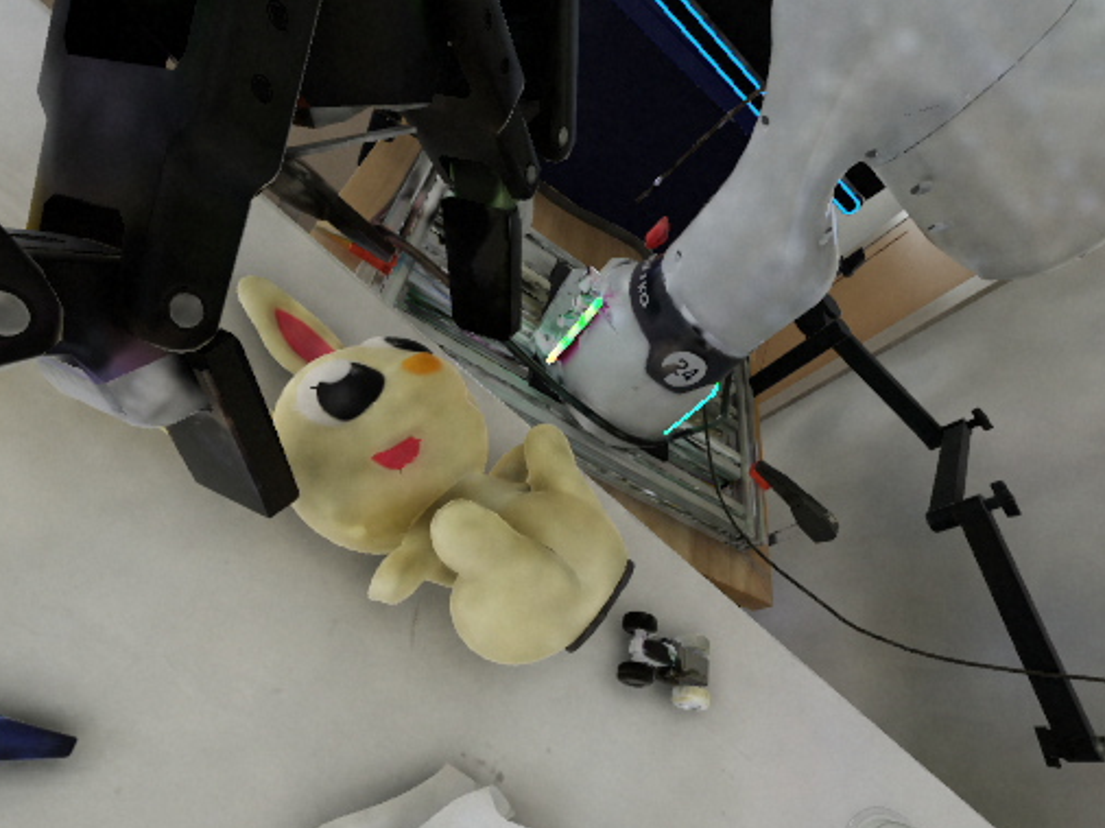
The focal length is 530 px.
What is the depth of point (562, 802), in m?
0.153
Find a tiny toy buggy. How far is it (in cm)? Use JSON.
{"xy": [667, 660], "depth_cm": 18.4}
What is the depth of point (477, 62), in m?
0.101
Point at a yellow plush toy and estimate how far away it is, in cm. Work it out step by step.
Location: (409, 409)
Edge pixels: (279, 399), (612, 605)
Apparent size = sqrt((612 - 279)^2 + (605 - 399)^2) = 392 px
Real size: about 9.2 cm
Distance = focal length * real size / apparent size = 530 * 9.2 / 392 = 12.4 cm
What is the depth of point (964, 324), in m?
1.497
